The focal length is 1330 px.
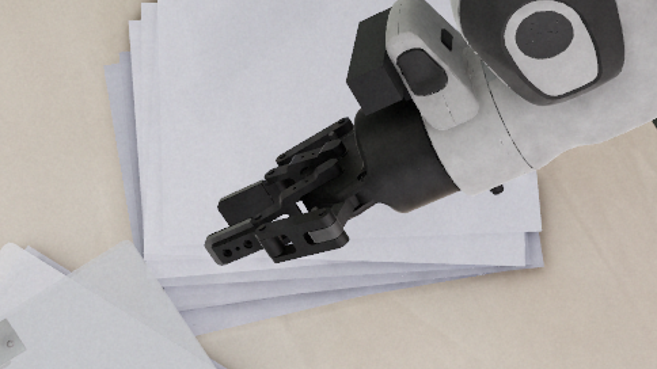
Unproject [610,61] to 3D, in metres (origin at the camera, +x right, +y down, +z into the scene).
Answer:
(0.160, -0.070, 0.747)

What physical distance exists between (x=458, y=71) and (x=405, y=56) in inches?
1.35

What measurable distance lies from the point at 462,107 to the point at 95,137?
14.83 inches

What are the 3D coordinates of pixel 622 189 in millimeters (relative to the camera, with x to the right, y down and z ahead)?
(244, 4, 1087)

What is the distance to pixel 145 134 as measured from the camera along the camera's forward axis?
1058 millimetres

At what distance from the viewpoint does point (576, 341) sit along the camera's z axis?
41.40 inches

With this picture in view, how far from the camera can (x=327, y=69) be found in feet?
3.542

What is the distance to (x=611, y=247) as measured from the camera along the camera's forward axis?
107.4cm

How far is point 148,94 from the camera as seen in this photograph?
1.067 m

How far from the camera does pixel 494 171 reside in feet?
2.684

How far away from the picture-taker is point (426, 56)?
2.598ft

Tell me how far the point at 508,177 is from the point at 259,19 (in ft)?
1.096

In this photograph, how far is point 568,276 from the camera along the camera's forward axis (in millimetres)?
1065

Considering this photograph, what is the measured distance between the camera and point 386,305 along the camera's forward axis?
1049 millimetres

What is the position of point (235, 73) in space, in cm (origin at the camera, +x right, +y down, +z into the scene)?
(-7.3, -8.8, 107.3)
